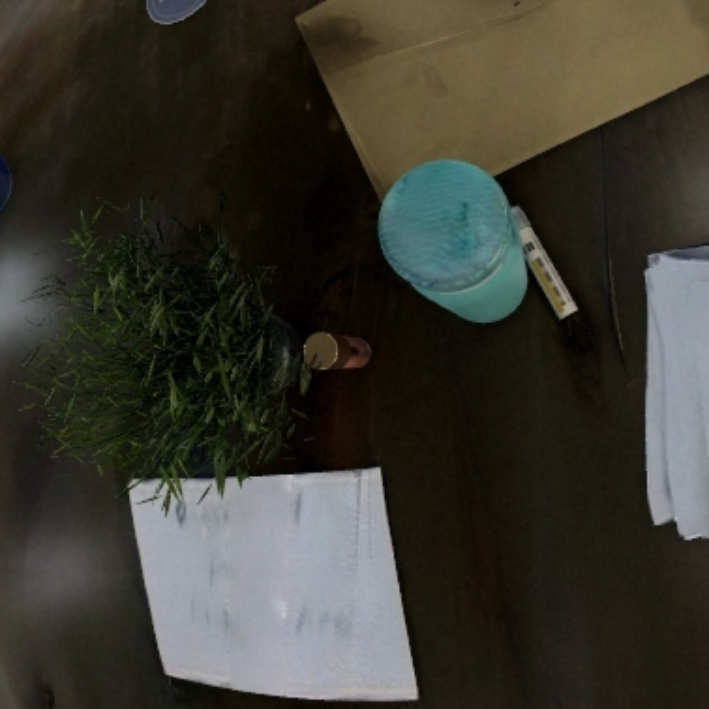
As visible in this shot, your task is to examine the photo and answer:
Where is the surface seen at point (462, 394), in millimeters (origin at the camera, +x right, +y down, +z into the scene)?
(86, 33, 454)

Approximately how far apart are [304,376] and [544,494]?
0.218m

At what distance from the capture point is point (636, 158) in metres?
0.409

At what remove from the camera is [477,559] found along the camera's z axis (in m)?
0.449

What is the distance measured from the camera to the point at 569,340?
42.7 centimetres

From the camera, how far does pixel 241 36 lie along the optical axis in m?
0.535

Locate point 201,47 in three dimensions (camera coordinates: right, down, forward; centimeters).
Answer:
(-17.8, -32.4, 55.1)

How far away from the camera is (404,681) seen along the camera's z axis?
18.32 inches

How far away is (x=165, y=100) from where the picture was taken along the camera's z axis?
56.2 cm

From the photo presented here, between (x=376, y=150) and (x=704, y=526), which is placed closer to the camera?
(x=704, y=526)

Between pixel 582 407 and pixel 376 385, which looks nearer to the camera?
pixel 582 407

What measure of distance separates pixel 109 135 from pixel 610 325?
1.832ft

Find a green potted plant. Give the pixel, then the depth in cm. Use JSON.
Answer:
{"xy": [267, 351], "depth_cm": 40.3}

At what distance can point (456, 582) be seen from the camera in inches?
17.87

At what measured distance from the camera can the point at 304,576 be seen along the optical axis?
0.496 metres

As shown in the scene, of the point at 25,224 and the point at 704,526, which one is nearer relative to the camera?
the point at 704,526

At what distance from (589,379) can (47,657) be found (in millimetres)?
739

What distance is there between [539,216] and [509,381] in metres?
0.136

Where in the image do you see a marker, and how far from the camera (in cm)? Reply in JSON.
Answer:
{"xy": [574, 329], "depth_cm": 41.2}
